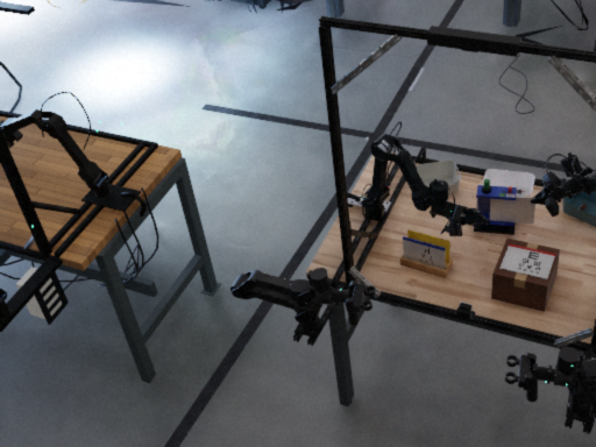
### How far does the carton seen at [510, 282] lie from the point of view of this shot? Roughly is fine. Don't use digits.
two hundred ninety centimetres

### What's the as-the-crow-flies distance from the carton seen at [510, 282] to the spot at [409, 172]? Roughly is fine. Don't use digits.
fifty-two centimetres

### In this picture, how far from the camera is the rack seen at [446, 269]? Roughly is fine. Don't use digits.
three hundred seven centimetres

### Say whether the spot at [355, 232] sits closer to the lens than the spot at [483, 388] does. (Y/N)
Y

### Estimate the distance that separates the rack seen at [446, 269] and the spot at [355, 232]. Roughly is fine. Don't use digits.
thirty-six centimetres

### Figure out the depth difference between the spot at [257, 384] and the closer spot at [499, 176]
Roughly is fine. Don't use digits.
fifty-four centimetres

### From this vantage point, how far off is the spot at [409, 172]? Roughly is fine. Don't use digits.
three hundred three centimetres

